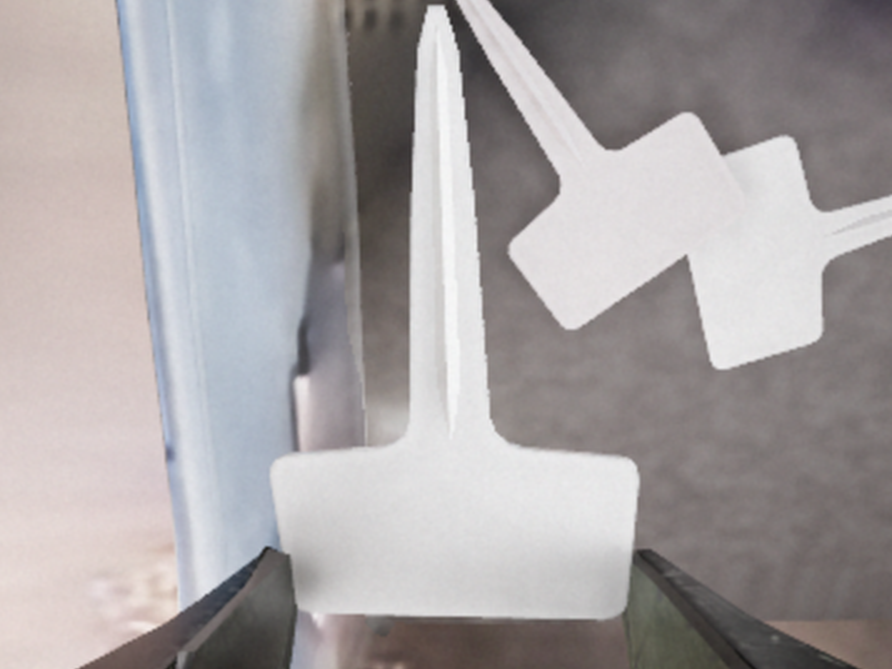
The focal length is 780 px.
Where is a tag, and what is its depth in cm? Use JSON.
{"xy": [411, 502], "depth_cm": 13.6}
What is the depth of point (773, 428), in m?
0.26
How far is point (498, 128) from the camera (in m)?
0.22
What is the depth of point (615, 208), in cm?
22.3
